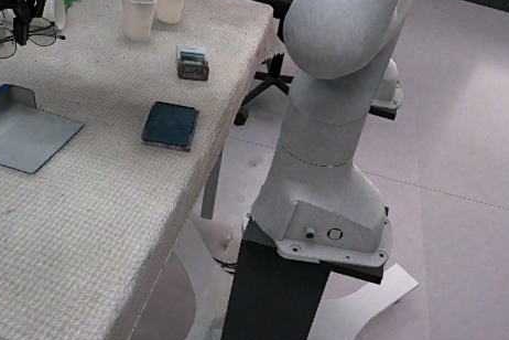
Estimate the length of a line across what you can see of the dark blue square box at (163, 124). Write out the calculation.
Actual size ≈ 8.6 cm
Opposite edges: (144, 121), (194, 131)
Apparent size = √((194 − 144)² + (131 − 121)²) = 51 px
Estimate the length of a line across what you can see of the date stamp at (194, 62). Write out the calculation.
Actual size ≈ 6.6 cm
Opposite edges: (175, 61), (208, 64)
Apparent size = √((208 − 175)² + (64 − 61)²) = 33 px
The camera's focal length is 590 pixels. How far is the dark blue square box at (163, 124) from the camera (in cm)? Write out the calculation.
Depth = focal length × actual size ÷ apparent size = 590 × 8.6 ÷ 51 = 99.5 cm
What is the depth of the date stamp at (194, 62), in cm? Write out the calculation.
Depth = focal length × actual size ÷ apparent size = 590 × 6.6 ÷ 33 = 118.0 cm
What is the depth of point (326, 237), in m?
0.854
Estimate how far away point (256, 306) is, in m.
0.949
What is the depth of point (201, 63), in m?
1.208
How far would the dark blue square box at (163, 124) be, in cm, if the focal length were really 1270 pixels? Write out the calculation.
Depth = focal length × actual size ÷ apparent size = 1270 × 8.6 ÷ 51 = 214.2 cm
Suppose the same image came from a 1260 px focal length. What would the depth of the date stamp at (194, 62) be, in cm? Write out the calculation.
Depth = focal length × actual size ÷ apparent size = 1260 × 6.6 ÷ 33 = 252.0 cm
